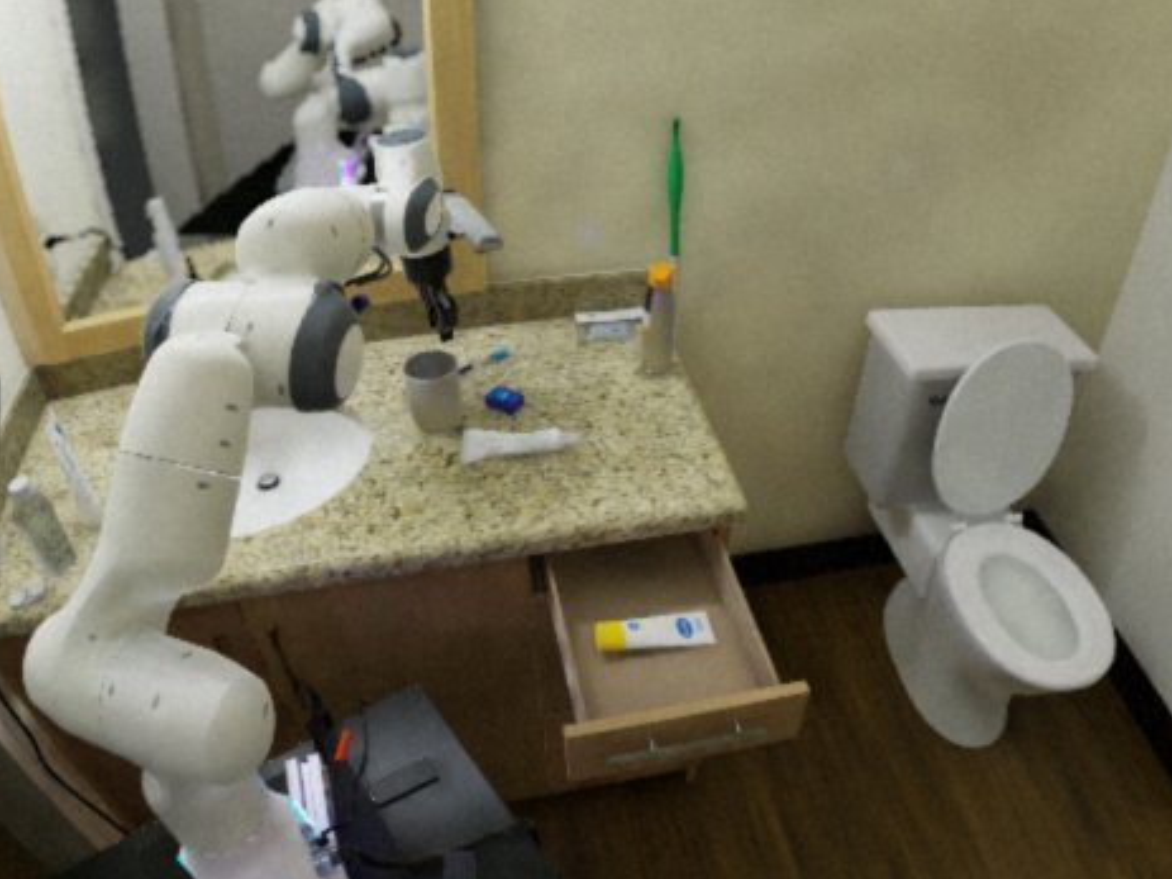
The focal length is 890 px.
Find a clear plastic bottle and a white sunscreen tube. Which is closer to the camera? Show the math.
Clear plastic bottle: pixel (41, 510), depth ≈ 98.6 cm
White sunscreen tube: pixel (626, 634), depth ≈ 121.3 cm
Depths: 98.6 < 121.3
Answer: clear plastic bottle
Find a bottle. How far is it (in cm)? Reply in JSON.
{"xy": [656, 325], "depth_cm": 137.6}
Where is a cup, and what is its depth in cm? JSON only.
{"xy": [423, 371], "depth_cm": 130.7}
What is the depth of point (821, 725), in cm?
200.3
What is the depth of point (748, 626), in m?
1.203
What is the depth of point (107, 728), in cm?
58.9
